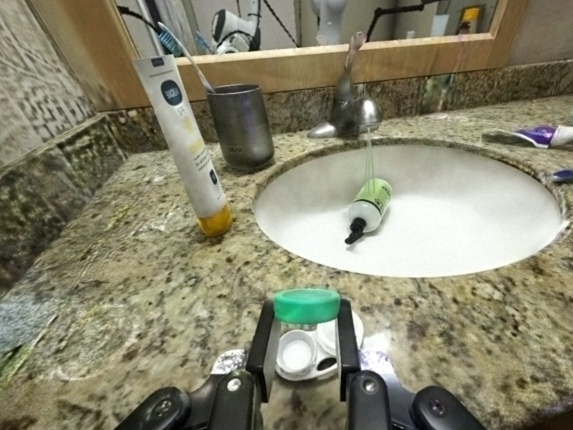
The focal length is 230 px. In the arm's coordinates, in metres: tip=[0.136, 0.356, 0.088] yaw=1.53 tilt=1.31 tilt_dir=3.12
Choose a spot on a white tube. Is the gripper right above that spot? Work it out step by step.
White tube: at (187, 150)
Going straight down, the gripper lands at: (313, 353)
Error right in the picture ≈ -0.108 m
Error up in the picture ≈ 0.139 m
Picture right, in the arm's axes = (cos(yaw), sin(yaw)) = (cos(1.53), sin(1.53)) = (0.041, 0.999)
Picture up, in the arm's axes = (-sin(yaw), cos(yaw)) = (-0.999, 0.041)
Move = error right × picture right + error up × picture up = -0.108 × (0.041, 0.999) + 0.139 × (-0.999, 0.041) = (-0.143, -0.102) m
Goal = tip + move = (0.136, 0.356) + (-0.143, -0.102) = (-0.007, 0.254) m
Distance to move = √((-0.143)² + (-0.102)²) = 0.176 m
Lined up (within 0.02 m)? 0.176 ≥ 0.02, so no
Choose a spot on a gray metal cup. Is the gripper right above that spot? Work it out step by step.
Gray metal cup: at (244, 143)
Going straight down, the gripper lands at: (313, 353)
Error right in the picture ≈ -0.107 m
Error up in the picture ≈ 0.293 m
Picture right, in the arm's axes = (cos(yaw), sin(yaw)) = (cos(1.53), sin(1.53)) = (0.041, 0.999)
Picture up, in the arm's axes = (-sin(yaw), cos(yaw)) = (-0.999, 0.041)
Move = error right × picture right + error up × picture up = -0.107 × (0.041, 0.999) + 0.293 × (-0.999, 0.041) = (-0.297, -0.095) m
Goal = tip + move = (0.136, 0.356) + (-0.297, -0.095) = (-0.161, 0.261) m
Distance to move = √((-0.297)² + (-0.095)²) = 0.312 m
Lined up (within 0.02 m)? 0.312 ≥ 0.02, so no
